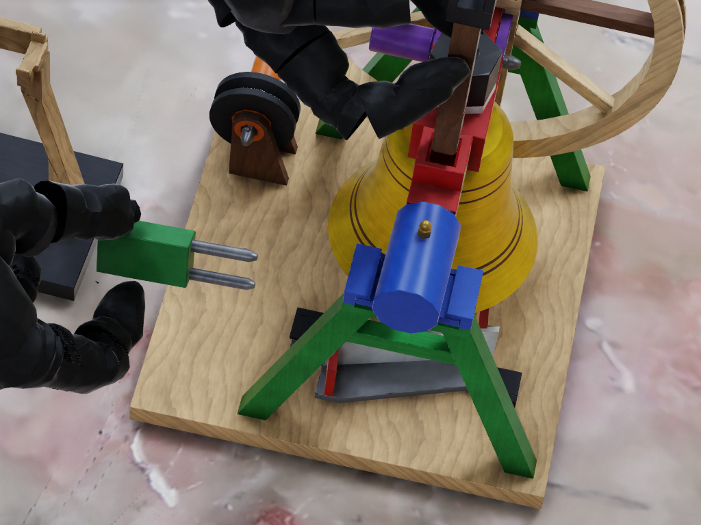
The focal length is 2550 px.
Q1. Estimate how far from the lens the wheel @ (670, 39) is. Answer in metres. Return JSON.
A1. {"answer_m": 1.068}

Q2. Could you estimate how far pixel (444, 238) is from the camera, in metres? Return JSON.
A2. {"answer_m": 0.999}

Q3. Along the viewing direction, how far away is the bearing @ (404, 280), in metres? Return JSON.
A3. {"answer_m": 0.982}

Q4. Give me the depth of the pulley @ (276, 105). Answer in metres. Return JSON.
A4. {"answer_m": 1.152}

